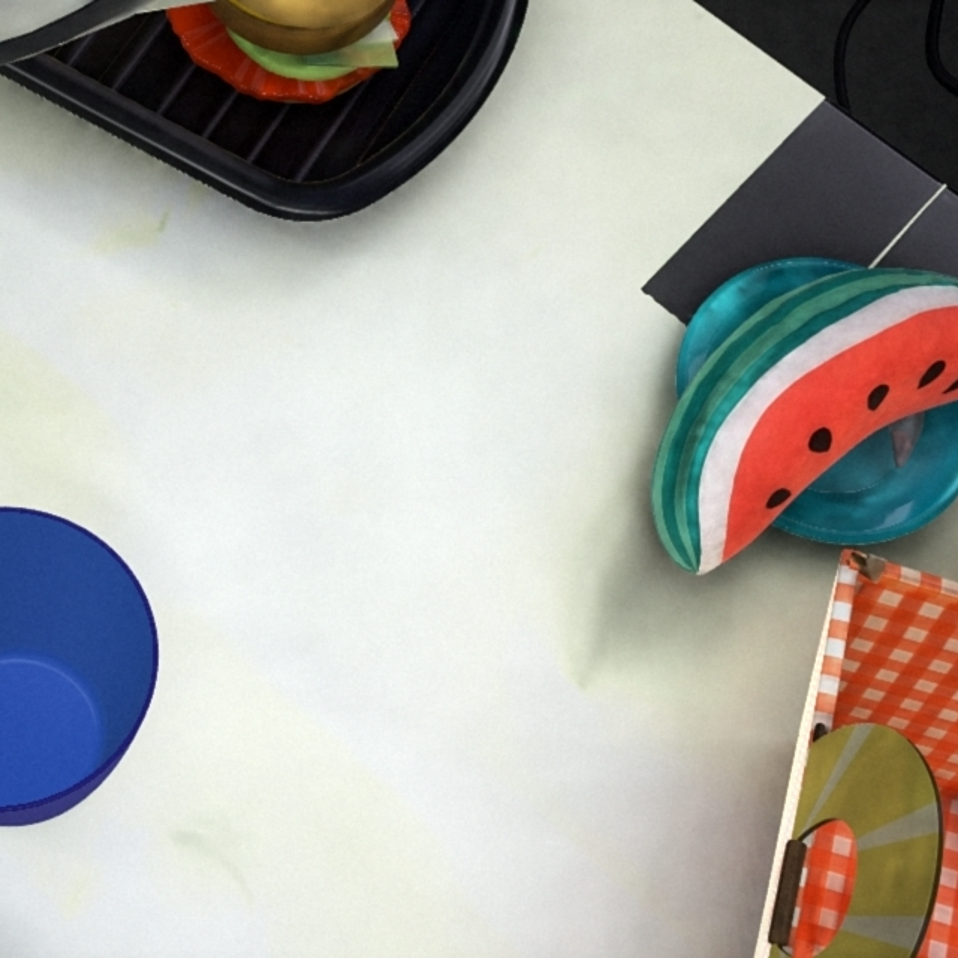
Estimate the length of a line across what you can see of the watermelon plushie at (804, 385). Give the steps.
Real size ~ 5.0 cm
Endpoints: (757, 312), (848, 451)
Size in the image = sqrt((848 - 757)**2 + (451 - 312)**2) = 166 px
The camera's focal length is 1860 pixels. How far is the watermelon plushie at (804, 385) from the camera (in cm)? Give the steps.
Distance from the camera = focal length * real size / size in the image = 1860 * 5.0 / 166 = 56.0 cm
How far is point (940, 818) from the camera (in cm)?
39.5
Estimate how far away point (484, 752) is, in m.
0.54
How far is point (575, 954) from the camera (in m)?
0.52
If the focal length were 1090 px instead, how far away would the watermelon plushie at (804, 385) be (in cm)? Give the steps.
Distance from the camera = focal length * real size / size in the image = 1090 * 5.0 / 166 = 32.8 cm
